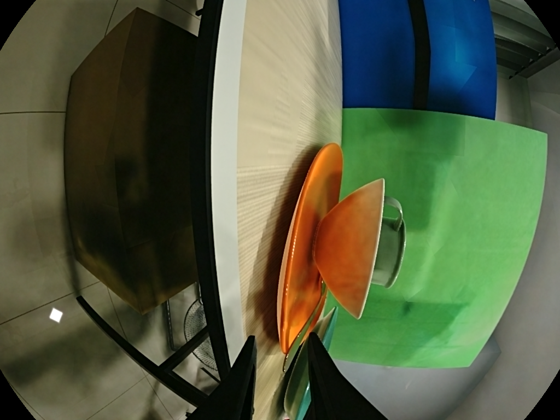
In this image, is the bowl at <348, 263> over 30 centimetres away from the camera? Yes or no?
no

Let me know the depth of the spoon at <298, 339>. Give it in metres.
0.172

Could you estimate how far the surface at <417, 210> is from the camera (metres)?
0.369

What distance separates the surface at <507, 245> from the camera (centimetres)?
29.8

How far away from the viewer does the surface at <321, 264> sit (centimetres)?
23.0

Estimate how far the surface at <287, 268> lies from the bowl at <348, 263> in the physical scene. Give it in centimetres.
8.6

